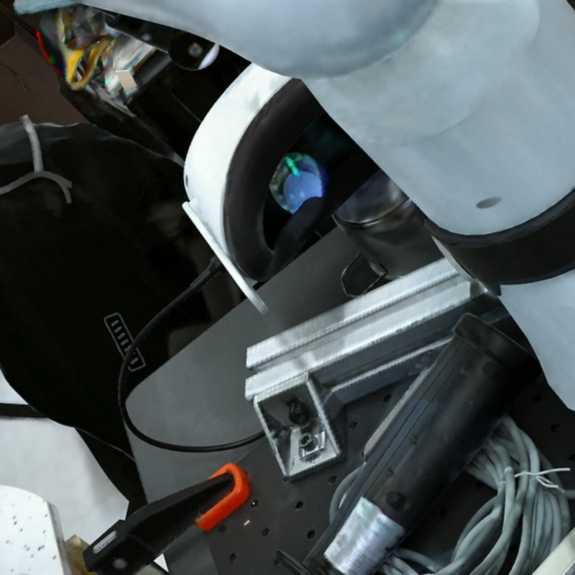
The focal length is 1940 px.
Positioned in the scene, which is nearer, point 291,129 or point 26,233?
point 291,129

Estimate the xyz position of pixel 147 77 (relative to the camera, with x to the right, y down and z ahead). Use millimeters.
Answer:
(-149, -222, 2056)

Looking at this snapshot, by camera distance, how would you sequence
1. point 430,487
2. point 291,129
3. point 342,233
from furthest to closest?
point 342,233 → point 291,129 → point 430,487

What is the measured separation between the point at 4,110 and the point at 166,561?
1524 mm

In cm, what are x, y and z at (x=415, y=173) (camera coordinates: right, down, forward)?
(5.5, -4.9, 83.9)

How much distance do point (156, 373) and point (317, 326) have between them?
0.195m

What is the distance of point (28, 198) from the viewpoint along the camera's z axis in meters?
2.181

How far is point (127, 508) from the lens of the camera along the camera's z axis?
7.619ft

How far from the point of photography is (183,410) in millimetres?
1251

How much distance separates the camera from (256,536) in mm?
1121

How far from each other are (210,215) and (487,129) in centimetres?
30.6

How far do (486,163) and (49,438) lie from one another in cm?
181.9

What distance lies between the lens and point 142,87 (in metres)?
2.051

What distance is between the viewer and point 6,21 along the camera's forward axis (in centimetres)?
263.8

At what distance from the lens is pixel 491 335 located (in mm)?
1007

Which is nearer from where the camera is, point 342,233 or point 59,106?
point 342,233

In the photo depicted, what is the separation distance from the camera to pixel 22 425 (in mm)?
2635

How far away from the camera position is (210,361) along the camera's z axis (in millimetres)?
1263

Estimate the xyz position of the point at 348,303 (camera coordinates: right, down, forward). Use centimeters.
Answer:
(3.5, 0.9, 112.4)

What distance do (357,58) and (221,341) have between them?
584 mm

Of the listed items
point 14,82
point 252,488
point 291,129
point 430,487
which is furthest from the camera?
point 14,82

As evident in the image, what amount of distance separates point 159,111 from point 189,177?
952 mm

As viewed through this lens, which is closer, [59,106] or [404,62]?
[404,62]
